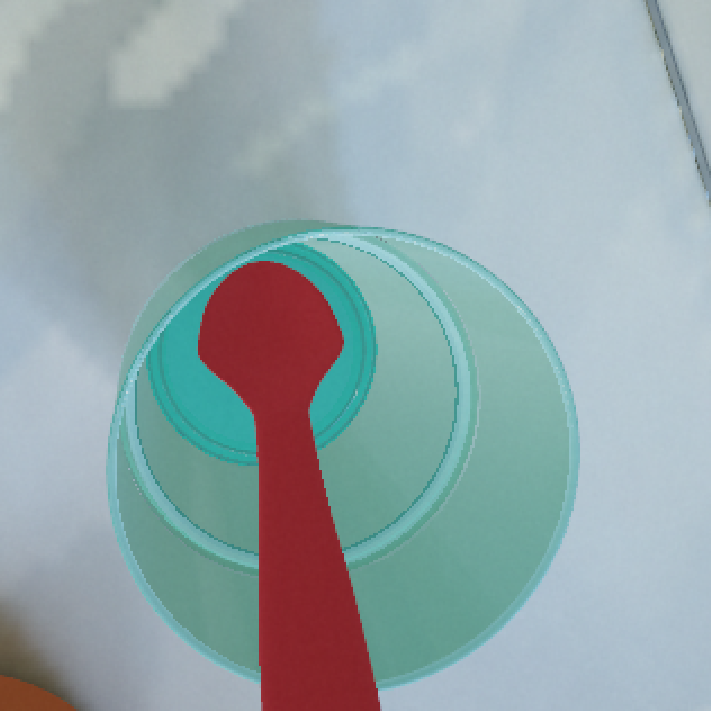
depth from camera for the red spoon @ column 307, row 579 244 mm
How far is the spot at pixel column 442, row 23 from where the picture was taken? 364 mm
camera to the spot at pixel column 462, row 154 distance pls 370 mm
So how far away from us is the spot at pixel column 624, row 475 in this picture? 395 mm
